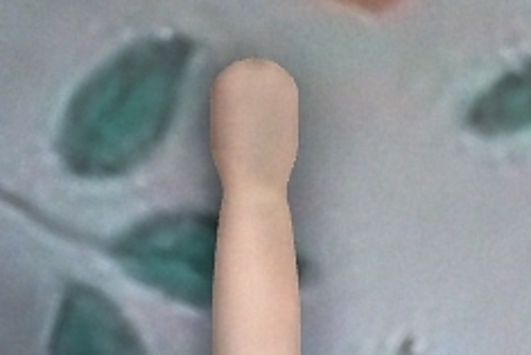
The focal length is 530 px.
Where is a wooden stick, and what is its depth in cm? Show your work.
Pixel: (247, 252)
Edge pixels: (212, 346), (300, 345)
Span in the image = √((300 − 212)² + (346 − 345)²) = 88 px
True span ≈ 1.5 cm
Depth = focal length × true span ÷ span in the image = 530 × 1.5 ÷ 88 = 9.0 cm
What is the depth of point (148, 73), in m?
0.095
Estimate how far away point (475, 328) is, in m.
0.104
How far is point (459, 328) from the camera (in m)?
0.104
